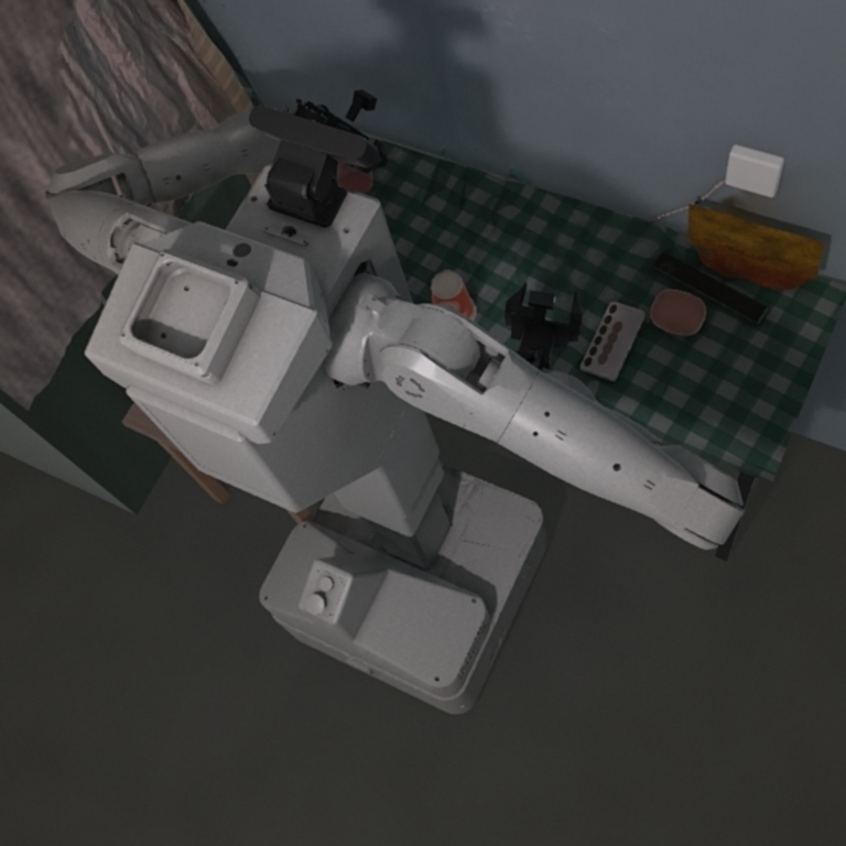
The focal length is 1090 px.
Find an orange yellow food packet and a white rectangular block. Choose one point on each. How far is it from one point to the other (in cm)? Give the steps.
Orange yellow food packet: at (755, 246), depth: about 201.1 cm
White rectangular block: at (618, 324), depth: about 209.1 cm
Difference in the image plane: about 27.5 cm
Depth difference = 209.1 - 201.1 = 8.0 cm
Total distance = sqrt(difference in the image plane^2 + depth difference^2) = sqrt(27.5^2 + 8.0^2) = 28.6 cm
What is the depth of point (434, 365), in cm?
141.7
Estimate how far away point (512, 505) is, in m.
2.516
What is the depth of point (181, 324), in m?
1.327
